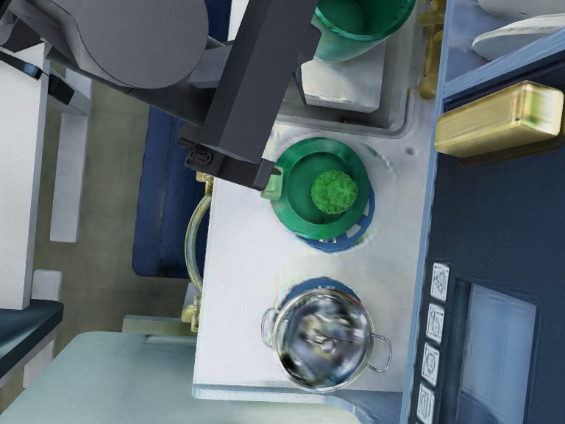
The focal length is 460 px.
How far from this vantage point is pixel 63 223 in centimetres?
127.0

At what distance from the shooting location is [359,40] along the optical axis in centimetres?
38.0

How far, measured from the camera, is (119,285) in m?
1.320

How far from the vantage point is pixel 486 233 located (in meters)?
0.209

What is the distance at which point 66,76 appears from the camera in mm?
1259

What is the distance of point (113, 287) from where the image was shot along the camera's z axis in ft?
4.324

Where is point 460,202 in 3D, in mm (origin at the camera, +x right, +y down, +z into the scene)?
(90, -5, 234)

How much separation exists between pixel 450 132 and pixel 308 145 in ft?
0.828

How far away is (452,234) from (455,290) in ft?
0.093

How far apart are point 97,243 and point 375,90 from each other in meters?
1.052

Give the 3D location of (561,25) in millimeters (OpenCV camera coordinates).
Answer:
(118, -79, 195)

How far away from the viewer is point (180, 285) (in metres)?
1.347

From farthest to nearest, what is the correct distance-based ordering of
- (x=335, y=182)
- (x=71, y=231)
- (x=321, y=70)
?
(x=71, y=231) → (x=321, y=70) → (x=335, y=182)

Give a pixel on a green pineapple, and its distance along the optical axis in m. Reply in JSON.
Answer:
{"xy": [327, 193], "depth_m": 0.418}

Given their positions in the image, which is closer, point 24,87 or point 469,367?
point 469,367

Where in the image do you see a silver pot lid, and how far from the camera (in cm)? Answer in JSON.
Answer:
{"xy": [329, 358], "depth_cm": 44.0}

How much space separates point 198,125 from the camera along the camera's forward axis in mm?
313

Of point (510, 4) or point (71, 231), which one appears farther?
point (71, 231)

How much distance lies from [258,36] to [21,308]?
52.0 cm
